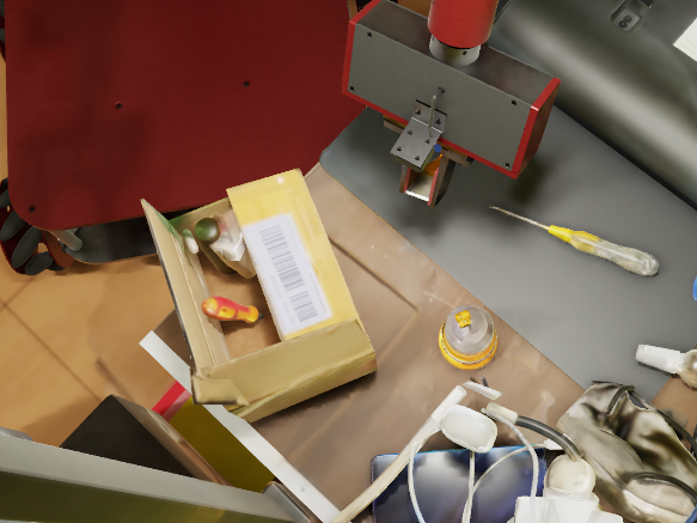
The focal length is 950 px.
Operator: Along the viewing direction, how far away is pixel 18,401?
Robot: 1693 mm.
Operator: Along the viewing direction, how far away is the brown cardboard box at 306,289?
Robot: 833 mm.
Operator: Along the viewing direction, how far away is pixel 236,60?
Robot: 1449 mm.
Operator: Along the viewing direction, how far away is pixel 502,441?
Robot: 892 mm.
Operator: Along the viewing direction, how far away is pixel 233,344?
Robot: 939 mm.
Operator: Along the viewing direction, how far away is pixel 263,144?
Robot: 1406 mm.
Operator: I'm wondering how far pixel 191,156 is from the brown cardboard box at 306,289.
Robot: 637 mm.
